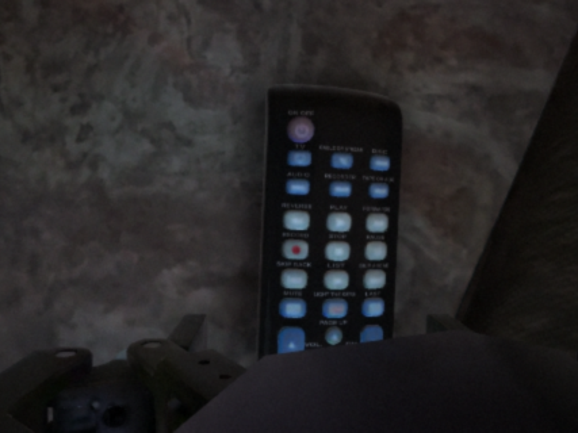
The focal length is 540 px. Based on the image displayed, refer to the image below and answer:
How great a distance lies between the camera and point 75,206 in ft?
0.601

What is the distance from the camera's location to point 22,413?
0.093 metres

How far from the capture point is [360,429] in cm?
3.2

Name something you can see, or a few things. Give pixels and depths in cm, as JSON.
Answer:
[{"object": "black remote", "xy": [318, 154], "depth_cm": 17.9}]

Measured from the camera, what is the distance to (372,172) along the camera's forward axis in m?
0.184

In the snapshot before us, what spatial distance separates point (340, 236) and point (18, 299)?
0.110 meters

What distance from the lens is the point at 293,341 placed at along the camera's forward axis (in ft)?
0.584

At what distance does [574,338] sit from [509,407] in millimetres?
161

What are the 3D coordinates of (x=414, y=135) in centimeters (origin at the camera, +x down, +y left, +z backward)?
(-3.2, -4.9, -21.5)

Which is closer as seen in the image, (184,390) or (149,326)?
(184,390)

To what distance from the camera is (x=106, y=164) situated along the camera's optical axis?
186mm

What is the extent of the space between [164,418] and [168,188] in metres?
0.104

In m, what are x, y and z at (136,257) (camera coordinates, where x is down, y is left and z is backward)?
(0.015, 0.054, -0.189)

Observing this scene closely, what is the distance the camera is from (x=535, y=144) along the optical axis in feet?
0.816

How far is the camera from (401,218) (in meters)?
0.214

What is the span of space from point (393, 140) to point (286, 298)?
0.065 metres

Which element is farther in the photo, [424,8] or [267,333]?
[424,8]

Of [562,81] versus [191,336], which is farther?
[562,81]
